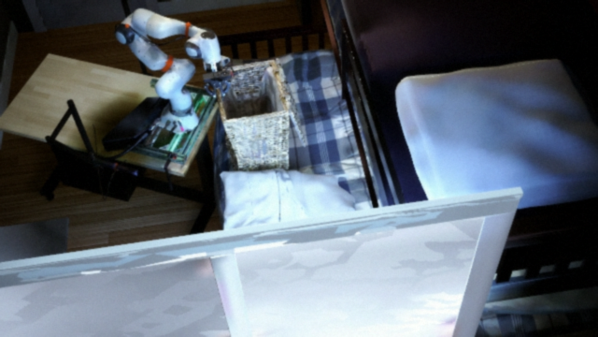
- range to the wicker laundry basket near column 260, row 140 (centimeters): 357
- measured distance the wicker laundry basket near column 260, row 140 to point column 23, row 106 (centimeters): 151
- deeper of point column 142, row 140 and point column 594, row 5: point column 142, row 140
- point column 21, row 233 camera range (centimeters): 361
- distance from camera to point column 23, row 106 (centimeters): 412
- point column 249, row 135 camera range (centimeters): 352
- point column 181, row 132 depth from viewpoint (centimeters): 389
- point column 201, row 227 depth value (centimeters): 432
